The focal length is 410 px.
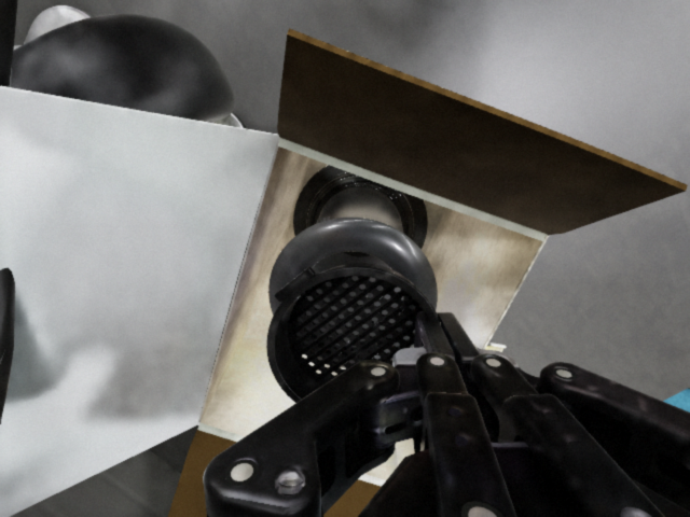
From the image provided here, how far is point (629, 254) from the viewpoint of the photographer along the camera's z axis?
32.5cm

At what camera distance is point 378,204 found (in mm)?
264

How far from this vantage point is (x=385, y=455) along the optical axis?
117mm

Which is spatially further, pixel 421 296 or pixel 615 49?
pixel 615 49

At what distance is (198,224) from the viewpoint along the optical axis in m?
0.149

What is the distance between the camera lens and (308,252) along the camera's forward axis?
19.2cm

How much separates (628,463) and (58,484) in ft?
0.641

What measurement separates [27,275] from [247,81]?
0.225 metres

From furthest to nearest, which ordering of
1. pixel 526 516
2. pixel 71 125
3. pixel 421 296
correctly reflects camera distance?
pixel 421 296 → pixel 71 125 → pixel 526 516

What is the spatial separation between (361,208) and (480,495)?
0.187 meters

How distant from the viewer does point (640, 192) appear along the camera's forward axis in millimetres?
95

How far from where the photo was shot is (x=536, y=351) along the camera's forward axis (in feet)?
1.192

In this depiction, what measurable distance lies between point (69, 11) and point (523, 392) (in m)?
0.345

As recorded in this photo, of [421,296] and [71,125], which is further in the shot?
[421,296]

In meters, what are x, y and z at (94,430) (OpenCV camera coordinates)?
(-0.098, 0.067, 0.161)

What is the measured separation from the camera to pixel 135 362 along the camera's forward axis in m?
0.160

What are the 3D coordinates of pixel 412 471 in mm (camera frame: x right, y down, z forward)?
(14, 44, 85)
